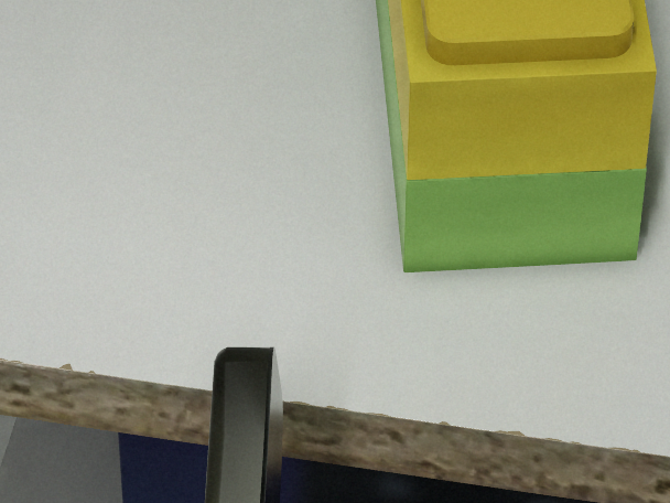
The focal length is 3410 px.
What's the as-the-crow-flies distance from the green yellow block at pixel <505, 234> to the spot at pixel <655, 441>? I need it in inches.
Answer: 1.4
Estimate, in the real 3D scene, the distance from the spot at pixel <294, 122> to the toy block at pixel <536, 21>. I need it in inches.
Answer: 2.2
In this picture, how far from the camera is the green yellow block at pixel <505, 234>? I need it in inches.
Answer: 18.1
